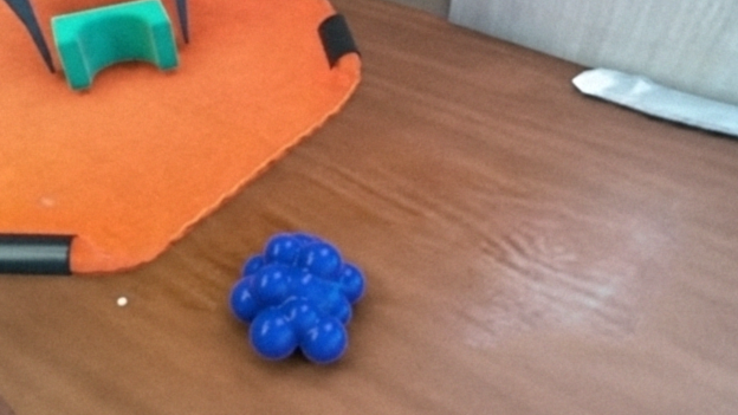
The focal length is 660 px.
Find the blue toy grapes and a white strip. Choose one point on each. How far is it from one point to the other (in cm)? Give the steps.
Blue toy grapes: pixel (308, 281), depth ≈ 23.2 cm
White strip: pixel (608, 85), depth ≈ 34.8 cm
Difference across the image ≈ 18.2 cm
Depth difference = 34.8 - 23.2 = 11.6 cm
Straight-line distance = sqrt(difference across the image^2 + depth difference^2) = sqrt(18.2^2 + 11.6^2) = 21.6 cm
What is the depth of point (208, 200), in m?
0.29
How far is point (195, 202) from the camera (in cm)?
29.5
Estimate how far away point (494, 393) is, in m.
0.22
